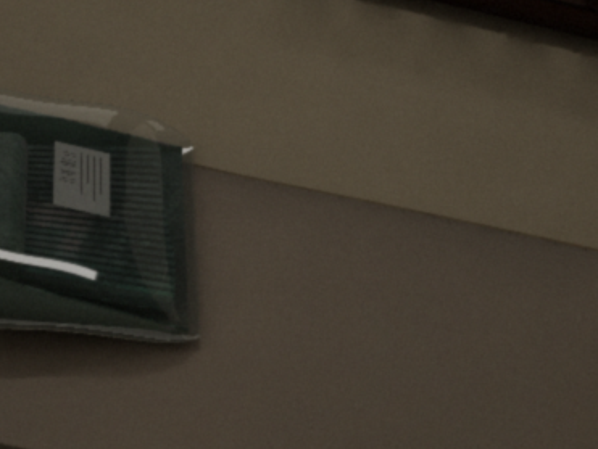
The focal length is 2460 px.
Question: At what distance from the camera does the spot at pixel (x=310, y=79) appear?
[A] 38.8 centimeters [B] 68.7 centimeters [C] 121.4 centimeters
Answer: C

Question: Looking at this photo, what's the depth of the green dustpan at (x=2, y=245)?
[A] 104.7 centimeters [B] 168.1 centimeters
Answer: A

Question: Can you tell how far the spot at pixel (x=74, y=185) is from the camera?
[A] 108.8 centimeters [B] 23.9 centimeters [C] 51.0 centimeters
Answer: A

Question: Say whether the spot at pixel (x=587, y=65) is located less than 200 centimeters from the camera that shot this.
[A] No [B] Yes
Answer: B

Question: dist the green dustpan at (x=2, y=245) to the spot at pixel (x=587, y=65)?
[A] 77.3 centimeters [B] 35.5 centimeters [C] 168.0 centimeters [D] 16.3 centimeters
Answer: B

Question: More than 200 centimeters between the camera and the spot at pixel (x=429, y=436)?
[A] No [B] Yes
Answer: A

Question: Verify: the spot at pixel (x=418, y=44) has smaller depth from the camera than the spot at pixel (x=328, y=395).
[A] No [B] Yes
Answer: A

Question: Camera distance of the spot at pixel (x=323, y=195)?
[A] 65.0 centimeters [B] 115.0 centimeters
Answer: B

